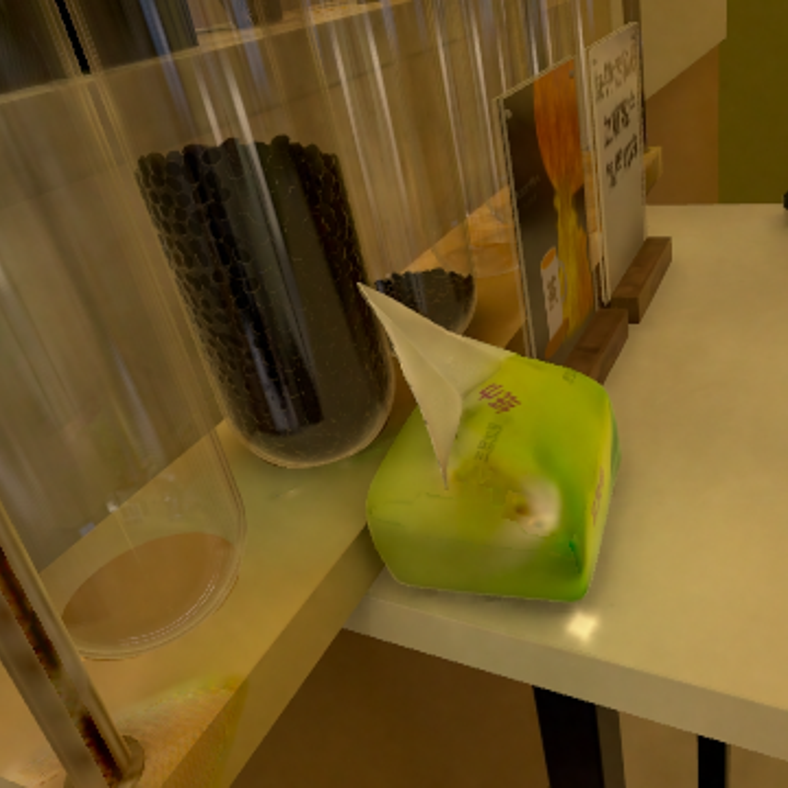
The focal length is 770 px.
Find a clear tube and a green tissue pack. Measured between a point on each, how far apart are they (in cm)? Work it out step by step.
Clear tube: at (320, 379), depth ≈ 39.0 cm
Green tissue pack: at (487, 438), depth ≈ 34.1 cm
Offset across the image ≈ 8.8 cm
Depth offset = 39.0 - 34.1 = 4.9 cm
Straight-line distance = √(offset across the image² + depth offset²) = √(8.8² + 4.9²) = 10.1 cm
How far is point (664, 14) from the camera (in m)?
1.385
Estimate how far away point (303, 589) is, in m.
0.339
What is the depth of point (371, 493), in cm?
34.9
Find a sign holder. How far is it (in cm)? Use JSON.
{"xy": [535, 165], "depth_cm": 43.1}
